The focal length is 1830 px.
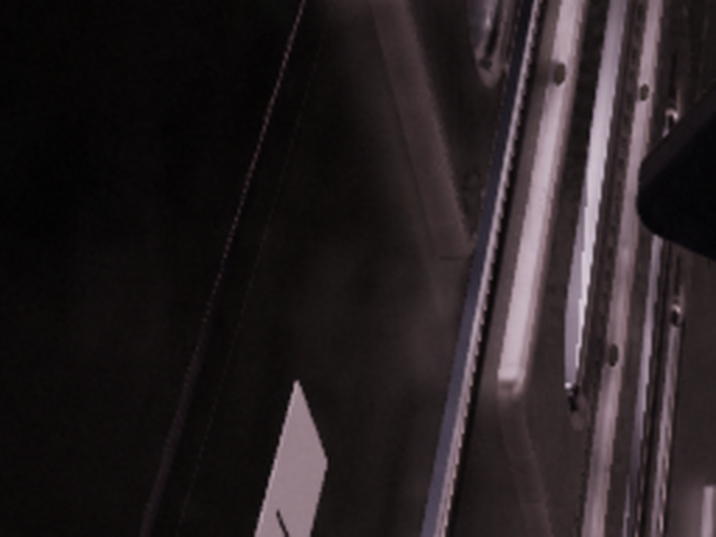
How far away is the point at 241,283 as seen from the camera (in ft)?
0.54

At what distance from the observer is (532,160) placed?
28.4 cm

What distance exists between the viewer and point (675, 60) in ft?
1.45

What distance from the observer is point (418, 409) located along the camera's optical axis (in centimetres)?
22.7

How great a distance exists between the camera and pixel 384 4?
20.2 cm

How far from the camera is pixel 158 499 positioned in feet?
0.48

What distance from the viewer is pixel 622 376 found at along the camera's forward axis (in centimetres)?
34.7

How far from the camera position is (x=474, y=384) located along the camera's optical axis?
246 mm

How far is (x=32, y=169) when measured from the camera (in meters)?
0.12

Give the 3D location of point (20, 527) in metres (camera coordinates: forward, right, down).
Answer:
(0.119, -0.022, 0.017)
